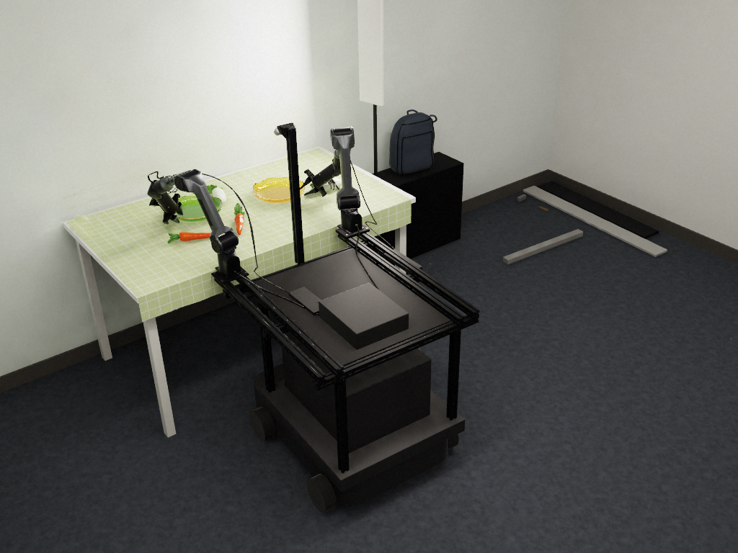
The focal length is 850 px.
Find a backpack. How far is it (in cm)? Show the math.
Pixel: (411, 138)
Edge pixels: (389, 140), (433, 143)
Size in pixels = sqrt((433 - 389)^2 + (143 - 140)^2) = 44 px
Actual size: about 25.4 cm
Distance = focal length * actual size / size in pixels = 850 * 25.4 / 44 = 490.7 cm
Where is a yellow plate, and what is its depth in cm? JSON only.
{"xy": [280, 191], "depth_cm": 400.1}
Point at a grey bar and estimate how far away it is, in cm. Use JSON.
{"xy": [507, 258], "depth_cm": 485.6}
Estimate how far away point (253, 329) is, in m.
4.35
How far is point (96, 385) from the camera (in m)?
3.98
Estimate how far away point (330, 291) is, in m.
3.32
